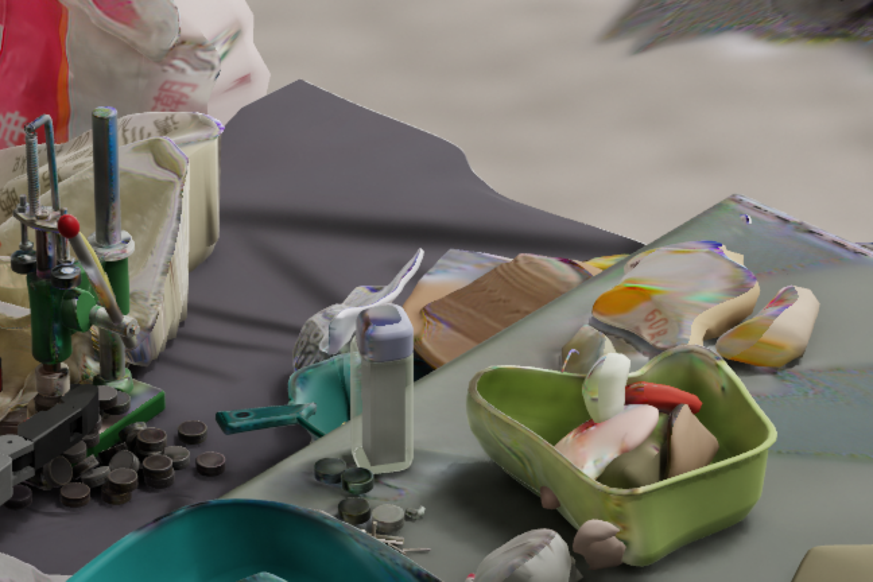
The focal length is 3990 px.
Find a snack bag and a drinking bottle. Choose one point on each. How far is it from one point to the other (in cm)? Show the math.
Snack bag: at (784, 330), depth ~ 429.9 cm
Drinking bottle: at (381, 395), depth ~ 408.3 cm
Difference in the image plane ~ 44.0 cm
Depth difference = 429.9 - 408.3 = 21.6 cm
Total distance = sqrt(difference in the image plane**2 + depth difference**2) = sqrt(44.0**2 + 21.6**2) = 49.0 cm
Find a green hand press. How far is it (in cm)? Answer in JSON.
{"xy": [58, 309], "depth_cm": 444.0}
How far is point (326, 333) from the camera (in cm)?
458.0
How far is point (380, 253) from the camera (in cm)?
493.2
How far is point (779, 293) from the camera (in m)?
4.371
